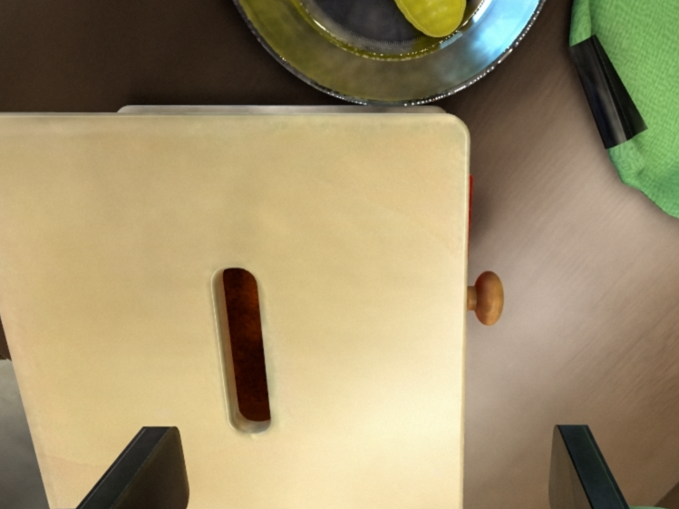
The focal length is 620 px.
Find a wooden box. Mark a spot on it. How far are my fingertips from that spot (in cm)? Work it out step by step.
Where the fingertips would meet: at (373, 434), depth ≈ 15.8 cm
Wooden box: at (189, 182), depth ≈ 18.5 cm
Ahead = object depth − fingertip depth = 18.5 − 15.8 = 2.7 cm
Right of the fingertips ≈ -5.7 cm
Down from the fingertips ≈ -7.0 cm
Distance = √(ahead² + right² + down²) = √(2.7² + (-5.7)² + (-7.0)²) = 9.4 cm
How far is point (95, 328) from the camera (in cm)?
20.1
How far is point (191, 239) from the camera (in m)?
0.191
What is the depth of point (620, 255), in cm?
30.8
